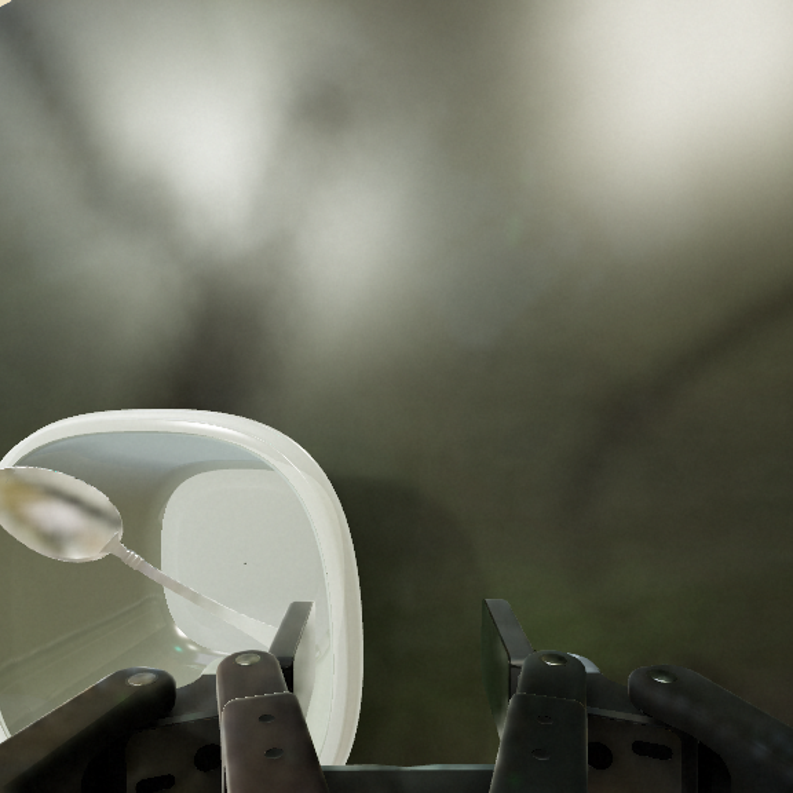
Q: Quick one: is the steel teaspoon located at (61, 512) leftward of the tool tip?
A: Yes.
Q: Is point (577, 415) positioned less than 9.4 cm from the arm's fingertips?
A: No.
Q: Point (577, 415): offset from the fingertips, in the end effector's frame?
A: 8.4 cm right; 5.2 cm up; 11.9 cm forward.
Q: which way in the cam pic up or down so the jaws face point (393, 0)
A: Up.
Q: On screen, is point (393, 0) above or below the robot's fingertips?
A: Above.
